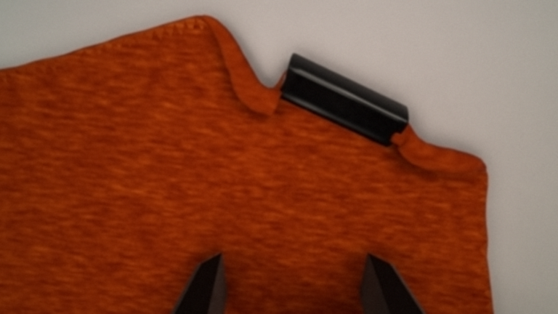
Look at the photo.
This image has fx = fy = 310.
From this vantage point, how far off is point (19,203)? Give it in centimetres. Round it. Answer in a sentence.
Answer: The distance between the lens and point (19,203) is 13 centimetres.
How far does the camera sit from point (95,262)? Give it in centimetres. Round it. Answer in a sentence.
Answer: Seen from the camera, point (95,262) lies at a depth of 13 centimetres.
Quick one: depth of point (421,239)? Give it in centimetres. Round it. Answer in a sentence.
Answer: From the viewpoint of this photo, point (421,239) is 13 centimetres away.
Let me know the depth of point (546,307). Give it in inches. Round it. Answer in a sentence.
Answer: Relative to the camera, point (546,307) sits at a depth of 5 inches.
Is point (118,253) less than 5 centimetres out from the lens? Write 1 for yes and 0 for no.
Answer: 0
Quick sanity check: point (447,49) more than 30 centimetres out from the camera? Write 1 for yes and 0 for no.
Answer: 0
